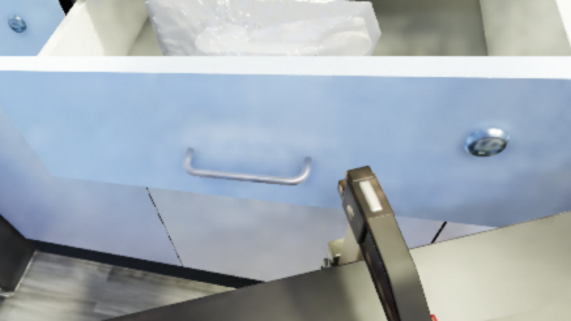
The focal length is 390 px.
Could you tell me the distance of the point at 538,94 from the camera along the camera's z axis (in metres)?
0.283

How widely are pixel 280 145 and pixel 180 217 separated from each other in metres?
0.487

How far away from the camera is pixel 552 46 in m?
0.361

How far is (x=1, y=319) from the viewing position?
35.43 inches

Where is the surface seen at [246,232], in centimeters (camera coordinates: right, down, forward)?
(-9.3, 14.8, 76.9)

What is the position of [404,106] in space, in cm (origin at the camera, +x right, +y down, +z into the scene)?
(6.7, -3.1, 29.7)

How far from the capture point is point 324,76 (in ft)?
0.928

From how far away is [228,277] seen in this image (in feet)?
3.138

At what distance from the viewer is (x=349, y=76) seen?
282mm

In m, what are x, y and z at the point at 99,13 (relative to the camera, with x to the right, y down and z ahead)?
(-0.225, -0.170, 0.446)

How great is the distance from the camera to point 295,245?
30.73 inches

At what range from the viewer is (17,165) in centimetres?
68.8

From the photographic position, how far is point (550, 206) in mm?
360
